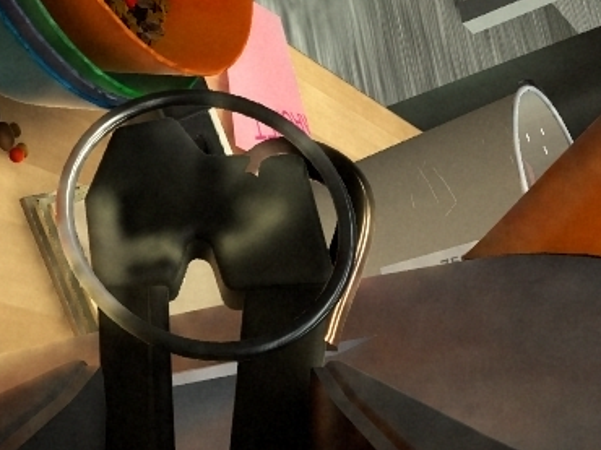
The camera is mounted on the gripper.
Looking at this photo, what's the depth of the spot at pixel (x=244, y=322)? Tell me briefly.

Depth: 10.0 cm.

is the black clip at (x=236, y=199) behind the spot at pixel (x=23, y=337) depth-wise

No

the depth at the spot at pixel (x=289, y=423)? Tell me briefly.

9.5 cm.

How far is the spot at pixel (x=346, y=309) from me, looking through this camera? Tell me briefly.

About 10.0 cm from the camera.

how about the spot at pixel (x=137, y=234), is it farther than 6 cm from the camera

Yes

Between the spot at pixel (x=453, y=275) and the spot at pixel (x=296, y=111), which is further from where the shot was taken? Answer in a sentence.

I think the spot at pixel (x=296, y=111).

Could you tell me how far apart the black clip at (x=236, y=199) and the spot at pixel (x=137, y=234) really are? Answer in a sentence.

It's about 0.9 cm.

What is the true 3D distance from the spot at pixel (x=244, y=322) to the spot at pixel (x=296, y=111)? Answer in a sentence.

I'd say 47.2 cm.

